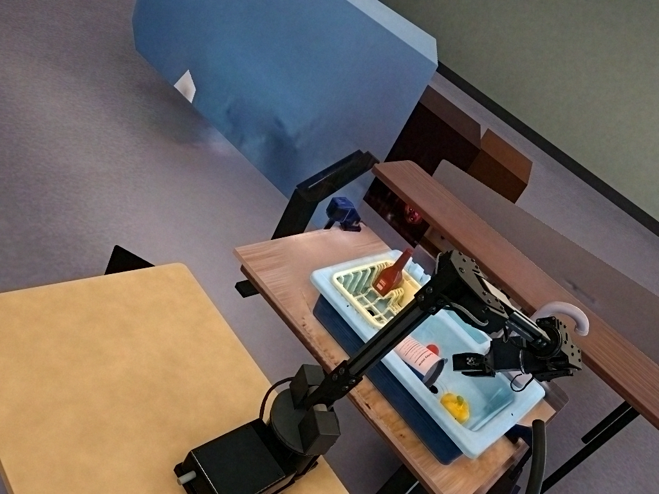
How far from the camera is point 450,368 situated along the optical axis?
1.029 m

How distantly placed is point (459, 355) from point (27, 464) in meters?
0.611

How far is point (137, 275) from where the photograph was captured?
95.6 cm

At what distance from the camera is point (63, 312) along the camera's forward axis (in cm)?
83.5

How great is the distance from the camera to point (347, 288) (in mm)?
1054

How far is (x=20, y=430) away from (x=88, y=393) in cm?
9.3

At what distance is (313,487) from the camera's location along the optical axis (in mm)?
791

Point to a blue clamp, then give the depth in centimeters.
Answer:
[340,208], 122.7 centimeters

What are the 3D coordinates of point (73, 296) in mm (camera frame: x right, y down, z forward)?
(-393, 76, 867)

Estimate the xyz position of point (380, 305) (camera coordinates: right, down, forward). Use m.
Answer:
(0.097, 0.113, 1.084)

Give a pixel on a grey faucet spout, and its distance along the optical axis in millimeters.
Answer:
[574, 313], 933 millimeters

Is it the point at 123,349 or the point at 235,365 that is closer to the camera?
the point at 123,349

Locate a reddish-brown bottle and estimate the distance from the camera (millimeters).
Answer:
(385, 280), 1052 millimeters

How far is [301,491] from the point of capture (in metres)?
0.779

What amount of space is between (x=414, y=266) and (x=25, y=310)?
0.679 m

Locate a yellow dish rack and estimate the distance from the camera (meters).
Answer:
[404,293], 1.074 meters

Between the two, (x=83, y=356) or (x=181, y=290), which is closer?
(x=83, y=356)

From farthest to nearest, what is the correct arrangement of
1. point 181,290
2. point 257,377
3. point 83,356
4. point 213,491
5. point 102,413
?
point 181,290 → point 257,377 → point 83,356 → point 102,413 → point 213,491

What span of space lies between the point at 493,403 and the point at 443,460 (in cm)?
17.2

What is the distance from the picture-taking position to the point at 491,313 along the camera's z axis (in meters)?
0.616

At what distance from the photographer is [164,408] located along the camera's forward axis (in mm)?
786
